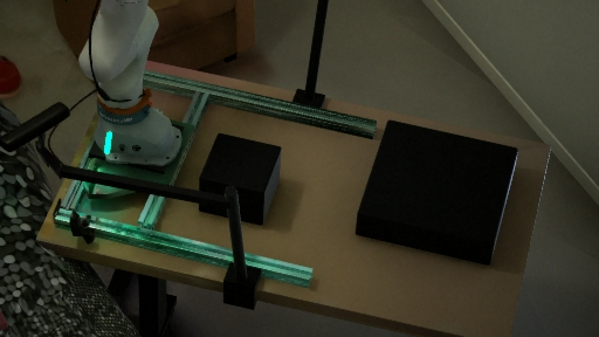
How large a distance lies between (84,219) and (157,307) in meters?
0.664

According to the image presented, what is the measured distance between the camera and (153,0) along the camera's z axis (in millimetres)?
5584

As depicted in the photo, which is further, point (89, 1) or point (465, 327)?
point (89, 1)

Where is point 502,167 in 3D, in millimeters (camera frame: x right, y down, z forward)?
(521, -2, 4587)

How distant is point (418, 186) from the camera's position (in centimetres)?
452.8

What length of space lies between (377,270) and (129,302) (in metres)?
1.140

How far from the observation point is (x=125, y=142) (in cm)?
454.2

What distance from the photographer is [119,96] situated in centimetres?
444.5

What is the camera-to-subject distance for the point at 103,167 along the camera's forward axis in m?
4.559

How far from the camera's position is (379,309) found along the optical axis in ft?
14.312

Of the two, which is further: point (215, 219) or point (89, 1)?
point (89, 1)

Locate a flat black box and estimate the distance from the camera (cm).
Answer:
(454, 214), 446.8 cm

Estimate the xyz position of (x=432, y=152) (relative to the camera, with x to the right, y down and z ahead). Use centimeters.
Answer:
(34.3, -4.1, 461.2)

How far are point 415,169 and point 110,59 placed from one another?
84.3 centimetres

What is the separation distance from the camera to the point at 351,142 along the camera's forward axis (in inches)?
186.92

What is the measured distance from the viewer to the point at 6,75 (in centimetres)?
583.6

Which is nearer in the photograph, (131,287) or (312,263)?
(312,263)

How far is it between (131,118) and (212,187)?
0.887ft
